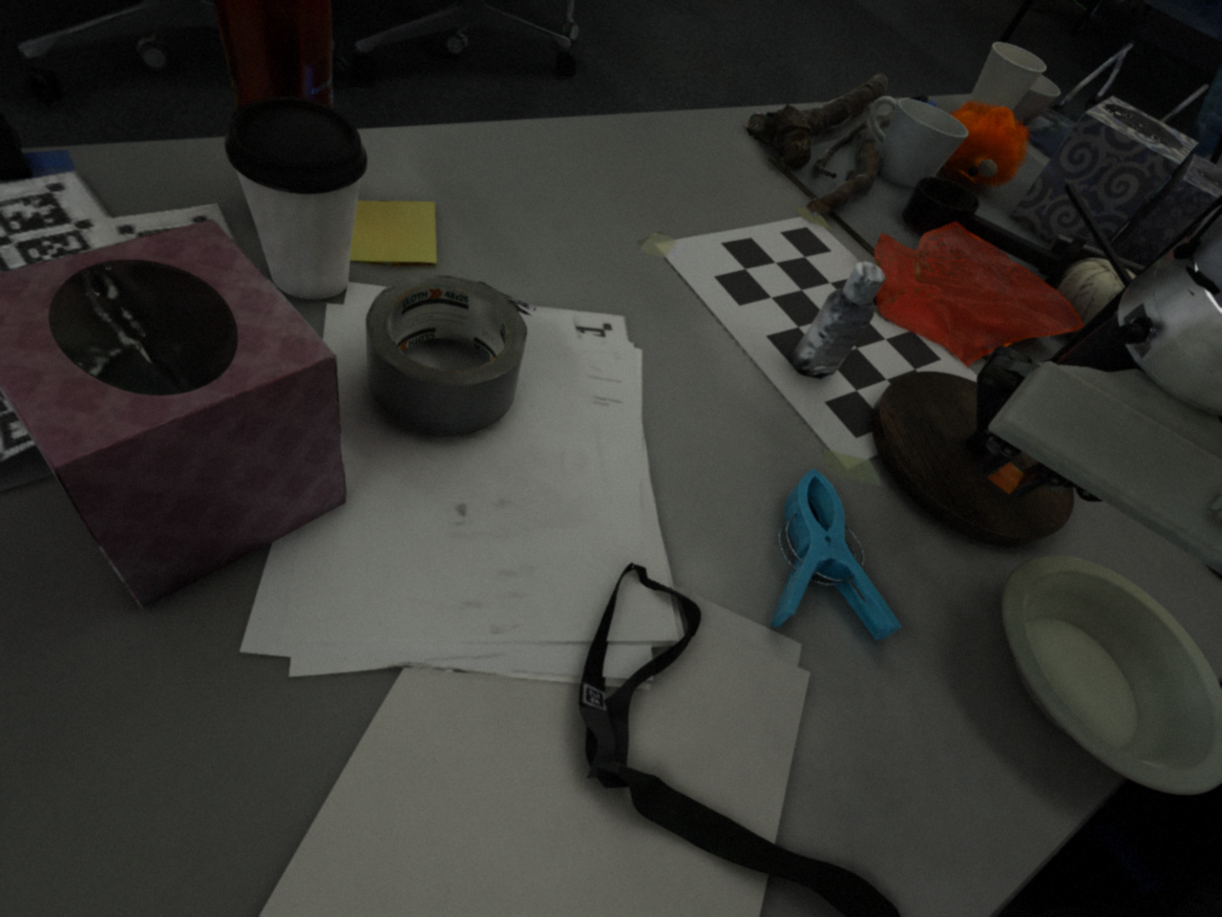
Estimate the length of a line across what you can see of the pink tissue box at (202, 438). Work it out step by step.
Physical size ≈ 16.3 cm
Opposite edges: (99, 247), (262, 547)
Size in pixels = √((262 − 99)² + (547 − 247)²) = 341 px
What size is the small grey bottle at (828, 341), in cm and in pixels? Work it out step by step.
Physical size ≈ 7.5 cm
Opposite edges: (807, 376), (853, 301)
Size in pixels = √((853 − 807)² + (376 − 301)²) = 88 px
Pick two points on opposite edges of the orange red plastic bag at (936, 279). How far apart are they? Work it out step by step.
Physical size ≈ 17.2 cm
Opposite edges: (877, 241), (1026, 338)
Size in pixels = √((1026 − 877)² + (338 − 241)²) = 178 px
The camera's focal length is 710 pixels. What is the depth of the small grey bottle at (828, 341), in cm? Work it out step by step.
Distance from the camera = focal length × physical size ÷ size in pixels = 710 × 7.5 ÷ 88 = 60.5 cm
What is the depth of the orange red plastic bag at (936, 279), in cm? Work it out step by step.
Distance from the camera = focal length × physical size ÷ size in pixels = 710 × 17.2 ÷ 178 = 68.6 cm
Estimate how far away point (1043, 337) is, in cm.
72.6
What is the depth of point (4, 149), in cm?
51.7
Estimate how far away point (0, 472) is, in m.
0.383
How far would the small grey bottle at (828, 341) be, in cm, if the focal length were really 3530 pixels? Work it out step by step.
Distance from the camera = focal length × physical size ÷ size in pixels = 3530 × 7.5 ÷ 88 = 300.9 cm
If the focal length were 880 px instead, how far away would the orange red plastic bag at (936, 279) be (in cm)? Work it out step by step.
Distance from the camera = focal length × physical size ÷ size in pixels = 880 × 17.2 ÷ 178 = 85.0 cm
